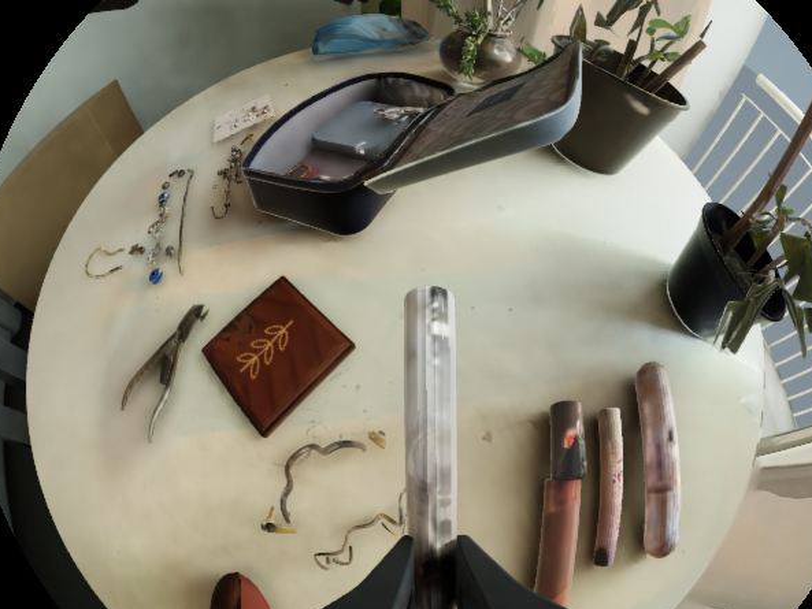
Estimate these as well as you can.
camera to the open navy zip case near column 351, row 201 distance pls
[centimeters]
18.7
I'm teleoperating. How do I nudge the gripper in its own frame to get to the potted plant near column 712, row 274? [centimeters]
18.9 to the right; 9.4 up; 8.4 forward
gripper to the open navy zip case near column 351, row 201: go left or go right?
left
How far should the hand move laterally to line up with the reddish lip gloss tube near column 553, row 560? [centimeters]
6.1 to the right
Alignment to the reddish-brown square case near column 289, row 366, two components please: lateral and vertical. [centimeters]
8.1 to the left; 3.5 up
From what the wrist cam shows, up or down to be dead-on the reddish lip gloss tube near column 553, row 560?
down
